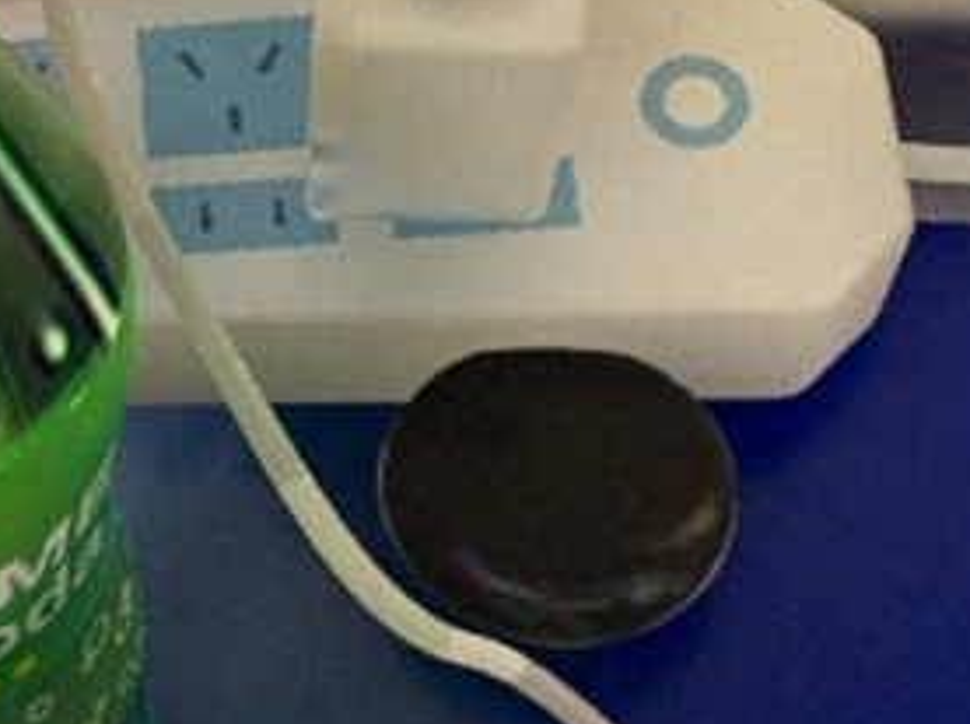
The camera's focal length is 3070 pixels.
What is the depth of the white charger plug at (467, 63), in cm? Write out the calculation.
Physical span ≈ 4.0 cm
Endpoints: (312, 55), (580, 69)
Apparent span = sqrt((580 - 312)^2 + (69 - 55)^2) = 268 px
Depth = focal length * physical span / apparent span = 3070 * 4.0 / 268 = 45.8 cm
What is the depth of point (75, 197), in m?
0.324
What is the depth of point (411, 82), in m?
0.455
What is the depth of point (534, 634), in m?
0.479
